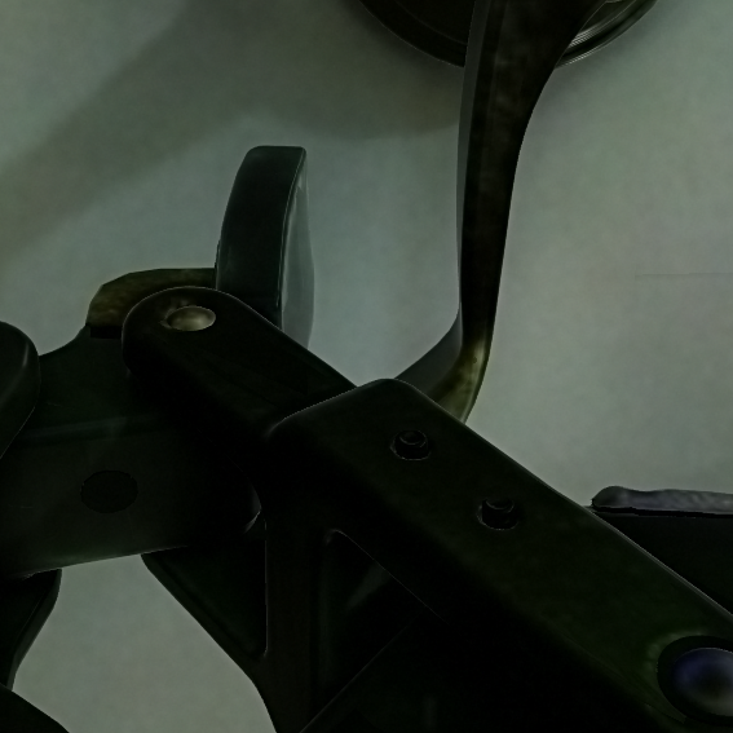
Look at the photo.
Q1. Give me the range from the camera to pixel column 144, row 36. Report lengths in cm.
A1. 21.1

Q2. Give me the range from the camera to pixel column 488, row 106. Report lengths in cm.
A2. 16.0

Q3. Give me the range from the camera to pixel column 347, row 326. Report lengths in cm.
A3. 23.9

Q4. Give me the range from the camera to pixel column 460, row 379. Report lengths in cm.
A4. 18.0

Q5. Give me the range from the camera to pixel column 588, row 592. Report lengths in cm.
A5. 8.2

Q6. Give me the range from the camera to pixel column 425, row 67. Report lengths in cm.
A6. 21.7

